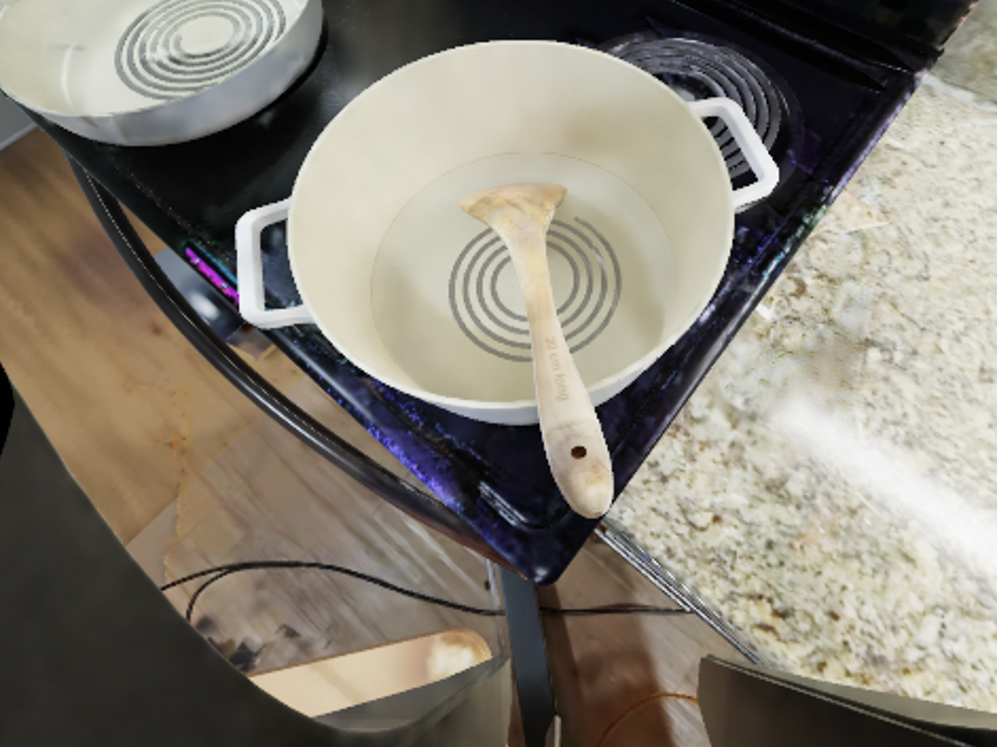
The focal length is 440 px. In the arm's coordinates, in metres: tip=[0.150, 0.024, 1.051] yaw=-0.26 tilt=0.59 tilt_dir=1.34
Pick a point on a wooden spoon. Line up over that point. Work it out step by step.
Wooden spoon: pixel (570, 434)
Spot straight below the gripper: (571, 535)
Gap right in the image ≈ -0.007 m
Gap up in the image ≈ 0.060 m
Image right, in the arm's axes = (cos(yaw), sin(yaw)) = (cos(-0.26), sin(-0.26)) = (0.966, -0.257)
Image up, in the arm's axes = (-sin(yaw), cos(yaw)) = (0.257, 0.966)
Move = gap right × image right + gap up × image up = -0.007 × (0.966, -0.257) + 0.060 × (0.257, 0.966) = (0.009, 0.060) m
Target = tip + move = (0.150, 0.024) + (0.009, 0.060) = (0.159, 0.084) m
Length of the move = √(0.009² + 0.060²) = 0.061 m
Lined up already (within 0.02 m)? 0.061 ≥ 0.02, so no
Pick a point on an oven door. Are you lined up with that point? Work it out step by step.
Oven door: pixel (434, 517)
Spot straight below the gripper: (571, 535)
Gap right in the image ≈ -0.116 m
Gap up in the image ≈ 0.035 m
Image right, in the arm's axes = (cos(yaw), sin(yaw)) = (cos(-0.26), sin(-0.26)) = (0.966, -0.257)
Image up, in the arm's axes = (-sin(yaw), cos(yaw)) = (0.257, 0.966)
Move = gap right × image right + gap up × image up = -0.116 × (0.966, -0.257) + 0.035 × (0.257, 0.966) = (-0.103, 0.064) m
Target = tip + move = (0.150, 0.024) + (-0.103, 0.064) = (0.047, 0.088) m
Length of the move = √((-0.103)² + 0.064²) = 0.121 m
Lined up (within 0.02 m)? 0.121 ≥ 0.02, so no
